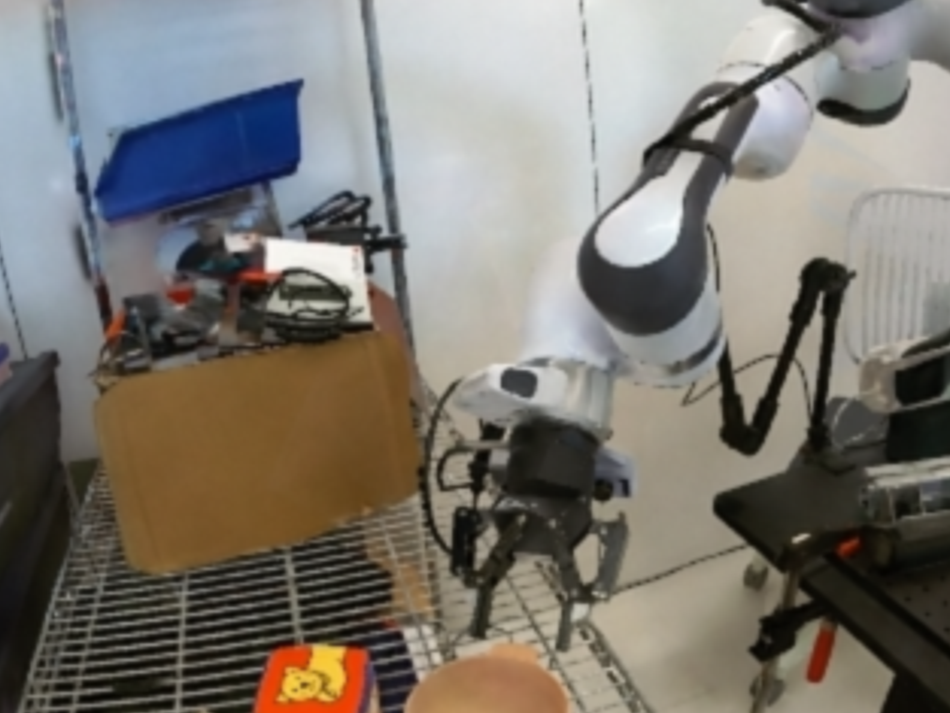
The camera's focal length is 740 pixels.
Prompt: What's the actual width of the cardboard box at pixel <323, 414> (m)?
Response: The true width of the cardboard box at pixel <323, 414> is 0.219 m.

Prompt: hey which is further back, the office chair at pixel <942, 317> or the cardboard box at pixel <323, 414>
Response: Between the office chair at pixel <942, 317> and the cardboard box at pixel <323, 414>, the object deeper in the scene is the office chair.

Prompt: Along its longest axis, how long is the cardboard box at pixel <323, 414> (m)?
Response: The longest visible dimension of the cardboard box at pixel <323, 414> is 0.355 m.

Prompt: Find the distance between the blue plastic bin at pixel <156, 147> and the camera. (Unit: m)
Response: The camera's distance to the blue plastic bin at pixel <156, 147> comes out to 1.025 m.

